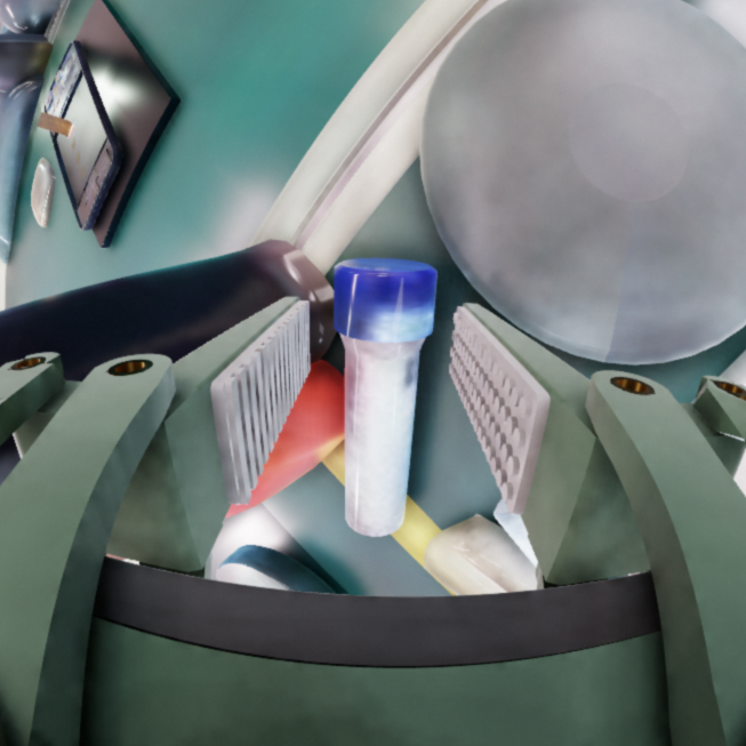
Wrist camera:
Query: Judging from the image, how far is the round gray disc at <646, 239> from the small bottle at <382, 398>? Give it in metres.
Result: about 0.095 m
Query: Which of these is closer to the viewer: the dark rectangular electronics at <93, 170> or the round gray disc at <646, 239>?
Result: the round gray disc
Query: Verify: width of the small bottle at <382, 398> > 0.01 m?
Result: yes
